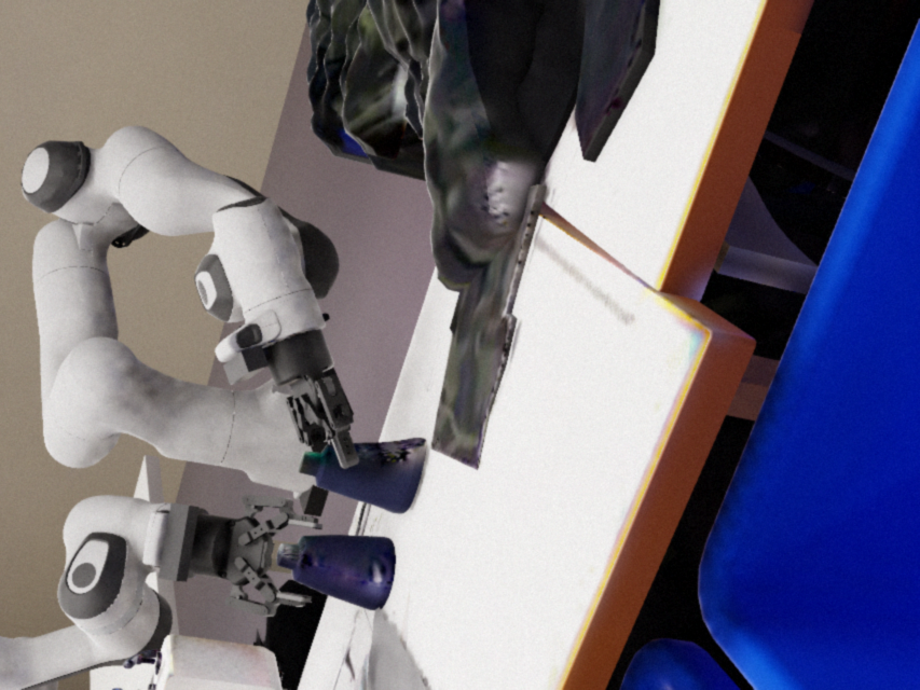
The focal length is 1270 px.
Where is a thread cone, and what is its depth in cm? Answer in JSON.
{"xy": [374, 559], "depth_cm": 151.4}
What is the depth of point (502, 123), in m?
1.305
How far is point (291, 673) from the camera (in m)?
3.009
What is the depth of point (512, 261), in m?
1.336
